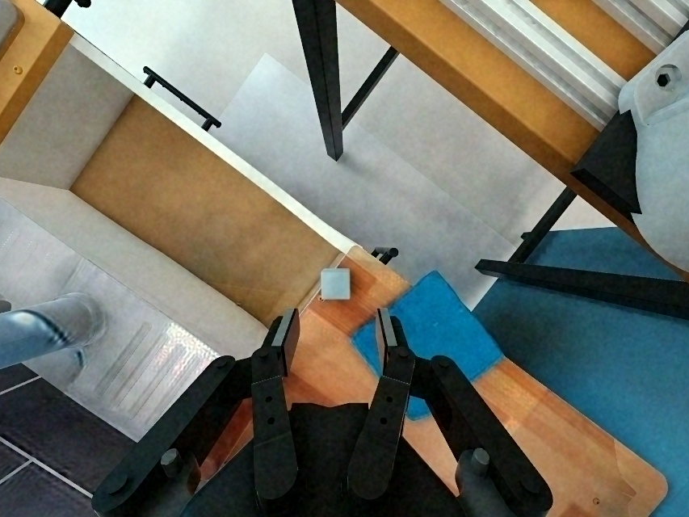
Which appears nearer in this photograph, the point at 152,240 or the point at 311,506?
the point at 311,506

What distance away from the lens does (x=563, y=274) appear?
0.46m

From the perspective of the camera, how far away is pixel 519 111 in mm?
194

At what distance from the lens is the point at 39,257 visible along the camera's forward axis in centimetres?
23.8

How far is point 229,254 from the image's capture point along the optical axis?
338 millimetres

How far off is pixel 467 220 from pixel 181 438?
80.6 centimetres

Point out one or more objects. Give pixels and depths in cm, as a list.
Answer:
- light blue-grey cube [332,287]: 21.0 cm

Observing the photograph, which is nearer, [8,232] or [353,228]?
[8,232]

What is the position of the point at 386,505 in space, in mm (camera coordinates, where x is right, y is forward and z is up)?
(12, 72, -70)

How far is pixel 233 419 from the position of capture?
6.48 inches

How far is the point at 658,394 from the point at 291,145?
856 mm

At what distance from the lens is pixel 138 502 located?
3.07 inches

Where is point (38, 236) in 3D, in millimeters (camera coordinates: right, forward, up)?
(-279, 237, 21)

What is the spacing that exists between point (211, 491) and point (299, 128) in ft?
2.66

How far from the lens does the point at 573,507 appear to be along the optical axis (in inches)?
9.60

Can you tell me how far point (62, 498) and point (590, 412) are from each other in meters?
0.56

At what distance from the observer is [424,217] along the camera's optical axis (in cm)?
75.3

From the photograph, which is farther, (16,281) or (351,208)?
(351,208)
